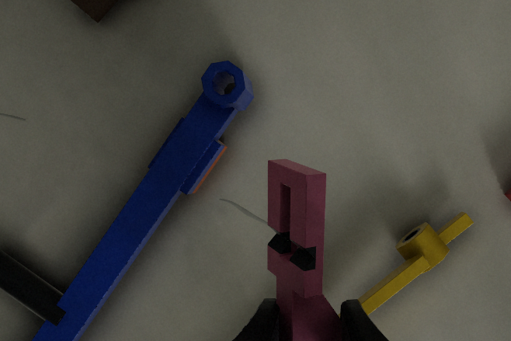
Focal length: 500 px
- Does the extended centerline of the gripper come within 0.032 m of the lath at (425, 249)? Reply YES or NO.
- NO.
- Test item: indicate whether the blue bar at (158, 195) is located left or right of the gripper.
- Left.
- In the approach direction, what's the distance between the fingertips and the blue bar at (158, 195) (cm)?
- 5.9 cm.
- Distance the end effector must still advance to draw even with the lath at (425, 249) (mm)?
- 51 mm.
